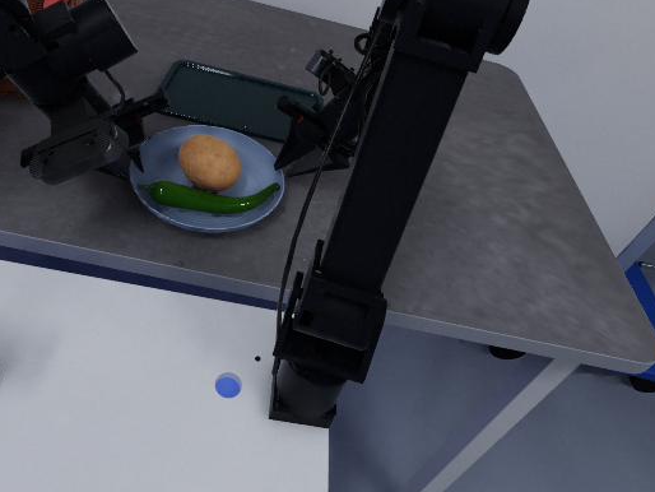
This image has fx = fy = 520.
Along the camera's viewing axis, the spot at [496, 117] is 1009 millimeters out.
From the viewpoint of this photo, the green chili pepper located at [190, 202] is 611 millimeters away.
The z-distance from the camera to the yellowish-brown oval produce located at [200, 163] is 614 millimeters.
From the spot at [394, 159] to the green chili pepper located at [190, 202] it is 326 millimeters.
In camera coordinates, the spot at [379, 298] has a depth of 417 millimeters.
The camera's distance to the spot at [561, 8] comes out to 1097 millimeters.
